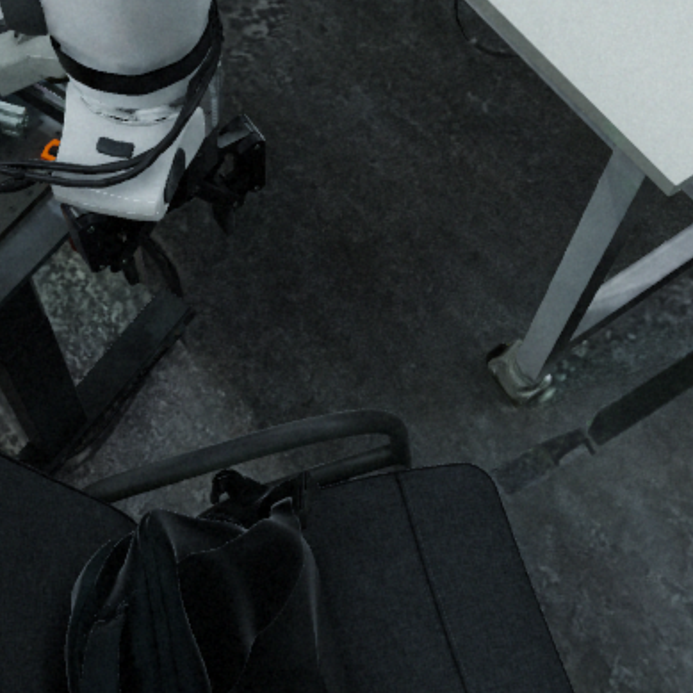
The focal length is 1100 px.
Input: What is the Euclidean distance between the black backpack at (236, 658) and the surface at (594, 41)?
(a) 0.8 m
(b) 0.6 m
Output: (a) 0.8 m
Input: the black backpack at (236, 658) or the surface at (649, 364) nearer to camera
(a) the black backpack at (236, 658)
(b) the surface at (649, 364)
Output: (a) the black backpack at (236, 658)
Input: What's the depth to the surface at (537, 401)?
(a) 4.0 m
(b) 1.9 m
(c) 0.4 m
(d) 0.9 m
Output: (b) 1.9 m
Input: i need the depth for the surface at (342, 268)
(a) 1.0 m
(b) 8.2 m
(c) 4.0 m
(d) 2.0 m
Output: (d) 2.0 m
